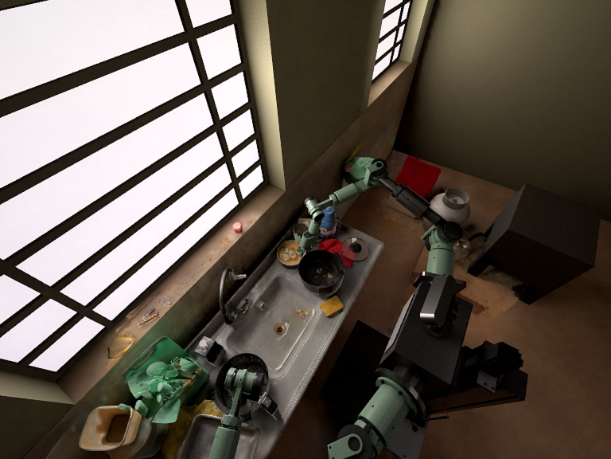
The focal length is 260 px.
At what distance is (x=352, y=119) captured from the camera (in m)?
1.875

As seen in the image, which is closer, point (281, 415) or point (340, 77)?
point (281, 415)

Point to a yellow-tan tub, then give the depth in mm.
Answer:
(99, 421), 896 mm

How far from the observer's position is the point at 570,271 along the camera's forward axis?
1821 mm

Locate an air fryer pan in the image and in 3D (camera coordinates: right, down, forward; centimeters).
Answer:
(318,267), at (7.6, 21.9, 152.5)

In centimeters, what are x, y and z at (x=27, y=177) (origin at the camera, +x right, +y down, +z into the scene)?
(-66.1, -12.4, 62.5)

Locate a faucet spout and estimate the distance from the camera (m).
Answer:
(231,319), 1.192 m

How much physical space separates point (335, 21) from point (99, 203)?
122.3 centimetres

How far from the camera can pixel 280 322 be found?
4.783 feet

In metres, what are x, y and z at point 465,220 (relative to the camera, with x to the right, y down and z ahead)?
(1.460, -0.084, 2.404)

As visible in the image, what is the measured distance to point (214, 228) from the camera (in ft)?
4.242

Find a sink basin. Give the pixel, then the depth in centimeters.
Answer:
(265, 336), 141.0 centimeters

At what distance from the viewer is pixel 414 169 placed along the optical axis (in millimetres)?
2810

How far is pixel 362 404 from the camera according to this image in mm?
1506

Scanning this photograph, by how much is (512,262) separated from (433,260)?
153.8 cm

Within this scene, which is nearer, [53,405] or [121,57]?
[121,57]

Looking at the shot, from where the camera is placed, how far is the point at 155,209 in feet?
3.171

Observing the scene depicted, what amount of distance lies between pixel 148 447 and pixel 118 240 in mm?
755

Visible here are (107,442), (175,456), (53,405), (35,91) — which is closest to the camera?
(35,91)

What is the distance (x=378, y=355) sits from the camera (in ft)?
5.448

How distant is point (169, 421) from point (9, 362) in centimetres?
49.3
